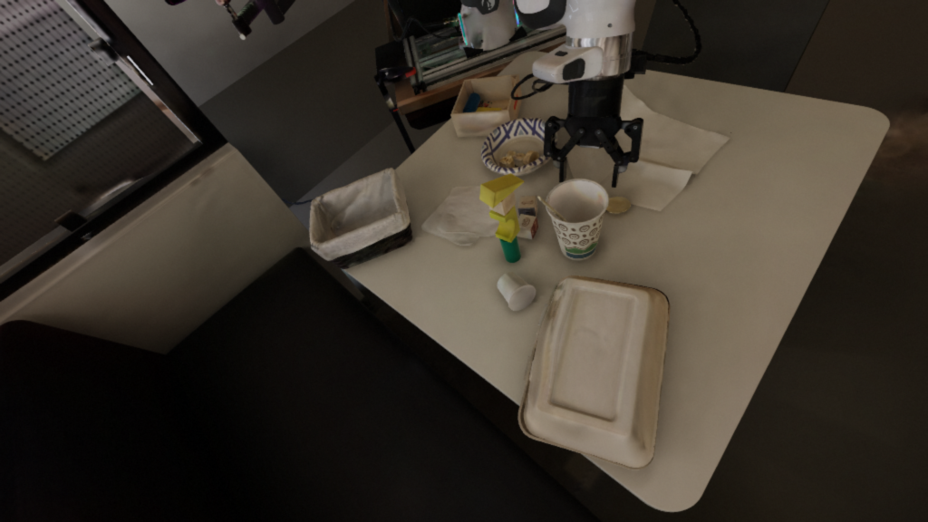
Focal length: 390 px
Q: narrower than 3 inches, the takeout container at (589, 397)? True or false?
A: false
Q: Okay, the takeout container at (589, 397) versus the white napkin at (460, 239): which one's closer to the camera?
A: I'd say the takeout container.
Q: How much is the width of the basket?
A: Around 7.3 inches, I'd say.
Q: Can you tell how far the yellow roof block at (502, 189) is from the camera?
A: 21.5 inches or so.
